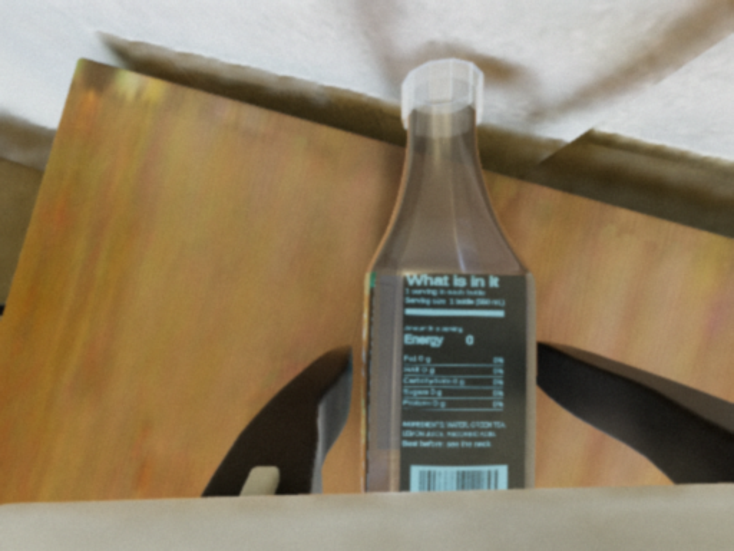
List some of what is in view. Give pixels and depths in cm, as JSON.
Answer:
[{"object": "bottle", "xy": [446, 350], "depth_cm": 11.5}]

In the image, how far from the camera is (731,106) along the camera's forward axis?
15.6 cm

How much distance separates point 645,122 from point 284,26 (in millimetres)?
195

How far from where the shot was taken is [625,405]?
0.336 ft

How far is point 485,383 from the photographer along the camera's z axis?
11.5 centimetres

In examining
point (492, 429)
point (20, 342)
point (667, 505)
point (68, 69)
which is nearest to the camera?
point (667, 505)

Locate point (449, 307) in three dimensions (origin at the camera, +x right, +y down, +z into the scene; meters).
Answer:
(0.029, 0.011, 0.115)

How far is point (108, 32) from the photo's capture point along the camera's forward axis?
18.2 centimetres

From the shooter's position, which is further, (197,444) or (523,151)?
(523,151)

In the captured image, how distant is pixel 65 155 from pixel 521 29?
22.9 cm

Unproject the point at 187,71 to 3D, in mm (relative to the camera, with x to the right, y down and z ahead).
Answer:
(-112, -127, 205)

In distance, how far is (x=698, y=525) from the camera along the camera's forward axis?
4.2 centimetres

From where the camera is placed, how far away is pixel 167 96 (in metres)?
0.179

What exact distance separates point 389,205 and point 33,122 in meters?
0.501

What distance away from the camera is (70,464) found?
175 mm

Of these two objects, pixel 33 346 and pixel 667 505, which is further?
pixel 33 346

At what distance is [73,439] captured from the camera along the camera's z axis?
17.6 centimetres

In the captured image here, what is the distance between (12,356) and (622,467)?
1.103 feet
